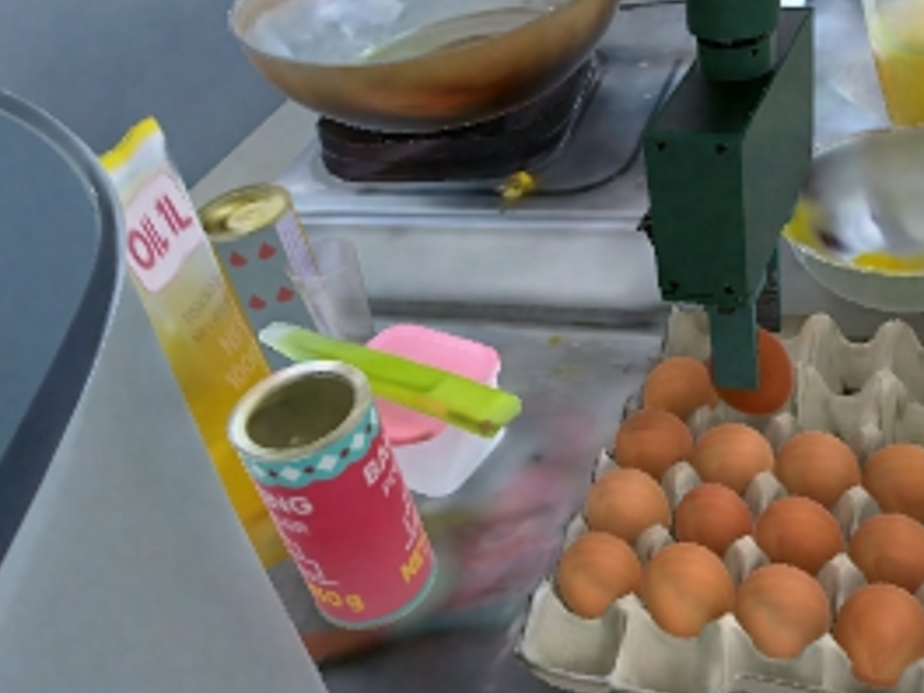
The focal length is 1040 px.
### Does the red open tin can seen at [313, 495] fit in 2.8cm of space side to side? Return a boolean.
False

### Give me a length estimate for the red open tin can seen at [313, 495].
15.4cm

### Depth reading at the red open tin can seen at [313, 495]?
52.0cm

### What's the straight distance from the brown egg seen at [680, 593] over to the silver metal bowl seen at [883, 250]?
37.9cm

